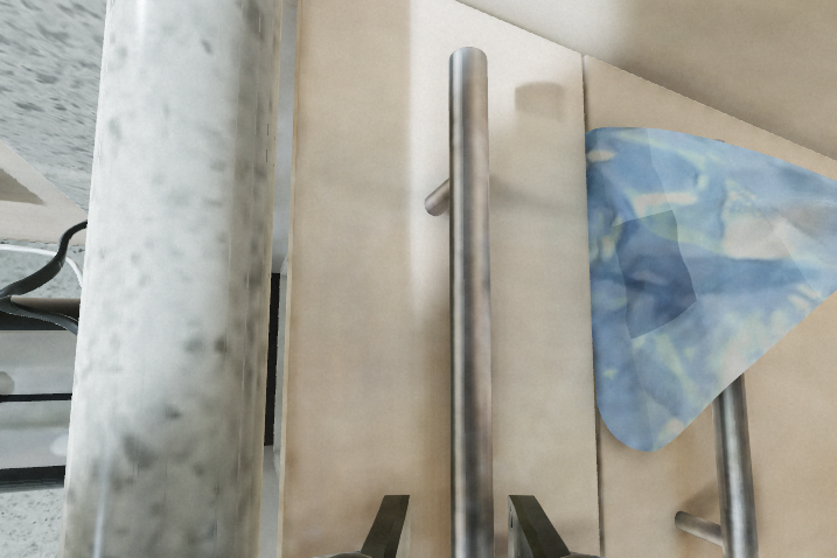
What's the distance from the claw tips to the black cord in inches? 9.2in
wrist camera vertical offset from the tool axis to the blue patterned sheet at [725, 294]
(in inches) up 2.7in
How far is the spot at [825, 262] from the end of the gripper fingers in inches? 5.8in
